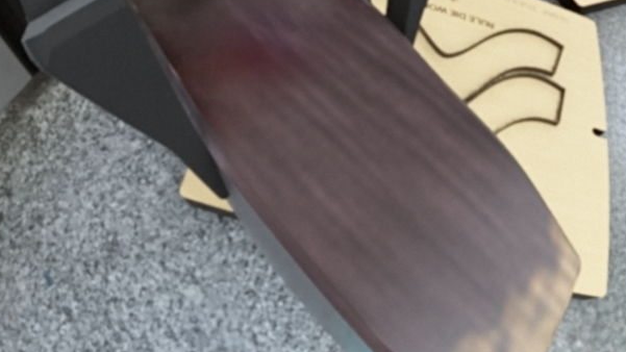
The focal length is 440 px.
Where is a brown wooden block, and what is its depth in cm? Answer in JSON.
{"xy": [392, 194], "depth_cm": 10.6}
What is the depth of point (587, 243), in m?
0.250
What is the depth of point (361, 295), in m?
0.094
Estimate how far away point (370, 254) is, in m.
0.098
